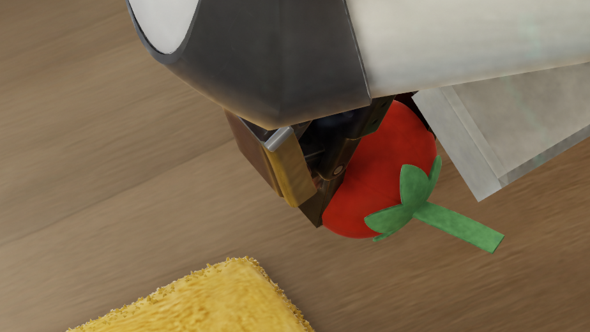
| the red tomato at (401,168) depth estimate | 81 centimeters |
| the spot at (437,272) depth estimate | 92 centimeters |
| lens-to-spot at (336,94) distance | 52 centimeters |
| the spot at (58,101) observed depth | 99 centimeters |
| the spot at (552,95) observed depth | 65 centimeters |
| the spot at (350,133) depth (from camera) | 77 centimeters |
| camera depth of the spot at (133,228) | 94 centimeters |
